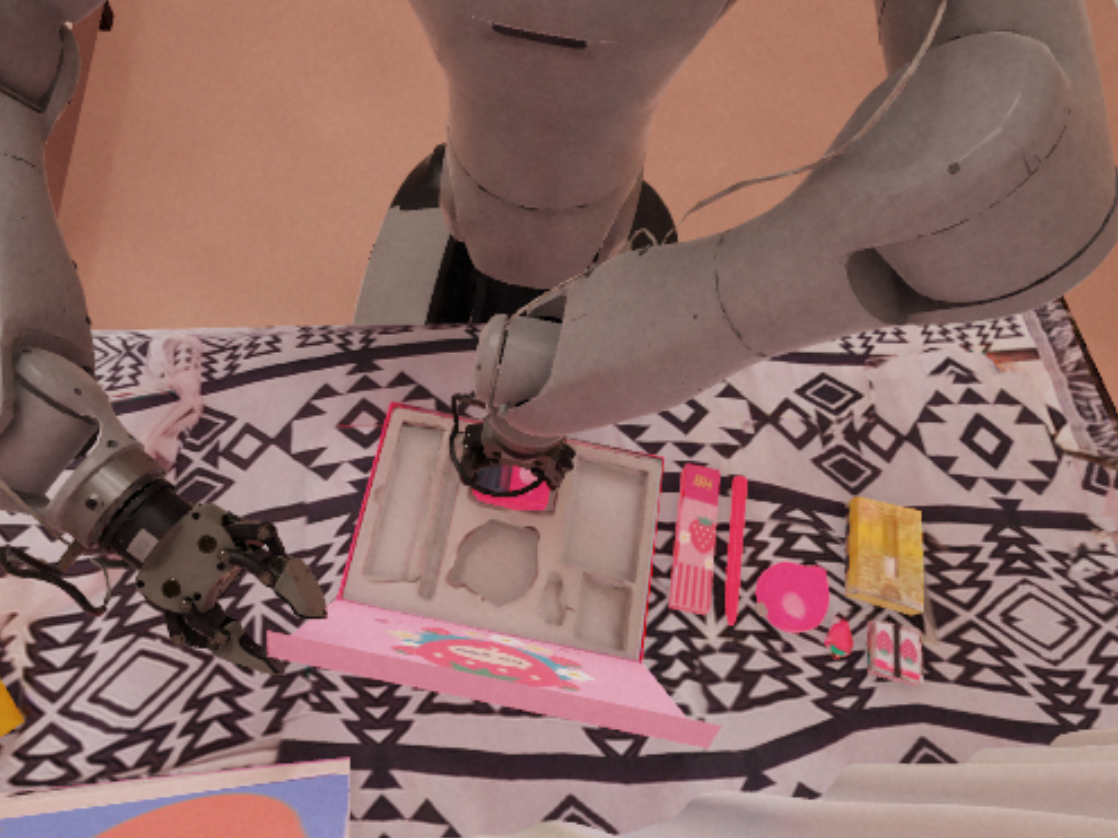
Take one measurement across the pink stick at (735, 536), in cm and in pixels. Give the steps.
Actual size ~ 17.5 cm
Edges: (729, 625), (740, 476)
Size in pixels = sqrt((740 - 729)**2 + (625 - 476)**2) = 149 px
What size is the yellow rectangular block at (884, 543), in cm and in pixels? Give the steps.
Actual size ~ 12.4 cm
Edges: (884, 501), (884, 607)
Size in pixels = 607 - 501 = 106 px
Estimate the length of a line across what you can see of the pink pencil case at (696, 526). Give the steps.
Actual size ~ 17.1 cm
Edges: (688, 611), (702, 468)
Size in pixels = sqrt((702 - 688)**2 + (611 - 468)**2) = 144 px
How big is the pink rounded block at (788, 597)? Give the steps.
Actual size ~ 7.9 cm
Edges: (756, 597), (828, 597)
Size in pixels = 828 - 756 = 72 px
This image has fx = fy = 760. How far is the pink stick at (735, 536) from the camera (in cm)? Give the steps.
Distance = focal length * actual size / size in pixels = 760 * 17.5 / 149 = 89.3 cm
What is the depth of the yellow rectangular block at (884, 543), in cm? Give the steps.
Distance = focal length * actual size / size in pixels = 760 * 12.4 / 106 = 88.9 cm
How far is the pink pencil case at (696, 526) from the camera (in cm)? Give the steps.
Distance = focal length * actual size / size in pixels = 760 * 17.1 / 144 = 90.3 cm
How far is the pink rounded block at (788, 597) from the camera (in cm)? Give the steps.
Distance = focal length * actual size / size in pixels = 760 * 7.9 / 72 = 83.4 cm
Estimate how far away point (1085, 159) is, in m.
0.33
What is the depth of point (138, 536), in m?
0.52
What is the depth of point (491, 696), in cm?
53.6
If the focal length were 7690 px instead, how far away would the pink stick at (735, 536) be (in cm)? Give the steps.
Distance = focal length * actual size / size in pixels = 7690 * 17.5 / 149 = 903.2 cm
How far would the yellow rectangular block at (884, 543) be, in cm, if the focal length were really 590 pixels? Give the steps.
Distance = focal length * actual size / size in pixels = 590 * 12.4 / 106 = 69.0 cm
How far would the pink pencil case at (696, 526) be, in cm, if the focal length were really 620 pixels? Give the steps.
Distance = focal length * actual size / size in pixels = 620 * 17.1 / 144 = 73.6 cm
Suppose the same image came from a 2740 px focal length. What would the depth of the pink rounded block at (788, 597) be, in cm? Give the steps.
Distance = focal length * actual size / size in pixels = 2740 * 7.9 / 72 = 300.6 cm
